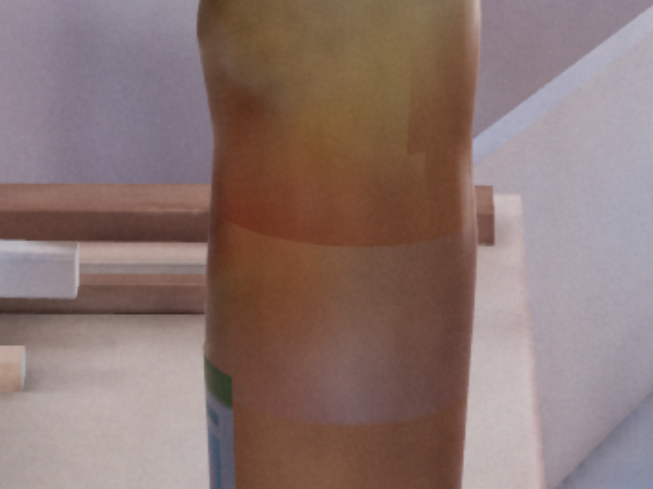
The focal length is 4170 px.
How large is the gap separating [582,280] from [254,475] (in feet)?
3.851

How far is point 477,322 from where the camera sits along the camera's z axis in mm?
1686

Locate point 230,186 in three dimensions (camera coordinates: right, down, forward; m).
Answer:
(-0.030, -0.018, 1.307)

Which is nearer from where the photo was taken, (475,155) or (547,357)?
(475,155)

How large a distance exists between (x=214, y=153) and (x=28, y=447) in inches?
10.79

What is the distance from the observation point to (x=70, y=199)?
1.781m

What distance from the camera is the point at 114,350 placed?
65.18 inches

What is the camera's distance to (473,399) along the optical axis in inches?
63.19

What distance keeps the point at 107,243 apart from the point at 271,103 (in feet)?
1.534

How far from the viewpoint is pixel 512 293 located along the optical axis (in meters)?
1.719

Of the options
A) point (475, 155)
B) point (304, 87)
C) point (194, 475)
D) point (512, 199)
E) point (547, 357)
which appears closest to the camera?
point (304, 87)

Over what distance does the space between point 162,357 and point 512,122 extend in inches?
28.84

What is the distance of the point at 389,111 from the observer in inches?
50.31

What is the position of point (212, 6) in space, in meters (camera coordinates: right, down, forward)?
(-0.035, -0.074, 1.293)

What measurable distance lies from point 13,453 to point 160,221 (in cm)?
23.9

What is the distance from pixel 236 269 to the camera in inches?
51.55

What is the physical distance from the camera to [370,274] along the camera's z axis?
1290 millimetres

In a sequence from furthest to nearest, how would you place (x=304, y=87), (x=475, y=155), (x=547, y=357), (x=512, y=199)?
(x=547, y=357), (x=475, y=155), (x=512, y=199), (x=304, y=87)

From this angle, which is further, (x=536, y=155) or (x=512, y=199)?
(x=536, y=155)

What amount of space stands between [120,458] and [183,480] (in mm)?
32

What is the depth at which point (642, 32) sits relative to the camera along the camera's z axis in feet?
8.274

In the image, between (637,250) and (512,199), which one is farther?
(637,250)

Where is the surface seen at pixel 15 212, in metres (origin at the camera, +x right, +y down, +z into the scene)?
(-0.132, -0.014, 1.770)
